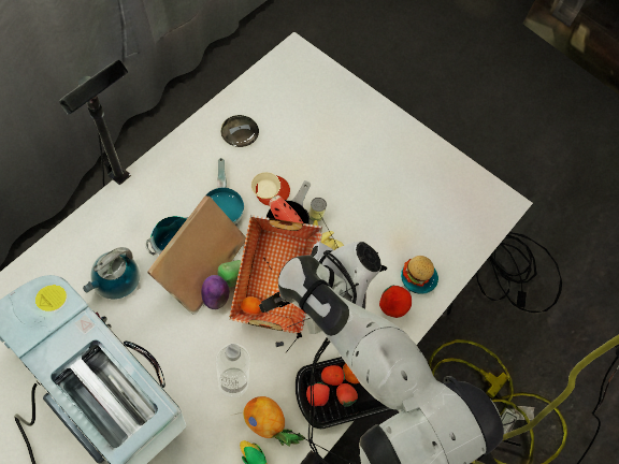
The toy hamburger at (418, 275) vs the light blue toaster oven at (40, 308): how much deeper into the scene is the first?
A: 30 centimeters
B: 14 centimeters
A
The brown cardboard box at (215, 242) vs the yellow cord at (572, 377): how much deeper into the scene is the first?
A: 63 centimeters
B: 110 centimeters
A
The spot at (81, 186) vs the orange toy pineapple at (264, 411): how much deeper into the scene is the first?
A: 191 centimeters
B: 114 centimeters
C: 69 centimeters
B
The spot at (22, 37) vs the spot at (129, 406): how much deeper into the scene is the first?
A: 42 centimeters
B: 20 centimeters
C: 10 centimeters
A
Need the closer of the spot at (148, 399) and the spot at (366, 72) to the camera.
A: the spot at (148, 399)
B: the spot at (366, 72)
A
How far is the brown cardboard box at (215, 242) to the orange toy pineapple at (264, 411)?
A: 66 centimeters
B: 98 centimeters
C: 45 centimeters
C
Need depth of the spot at (551, 134) from the camera.
A: 181 centimeters
B: 301 centimeters
C: 109 centimeters
B
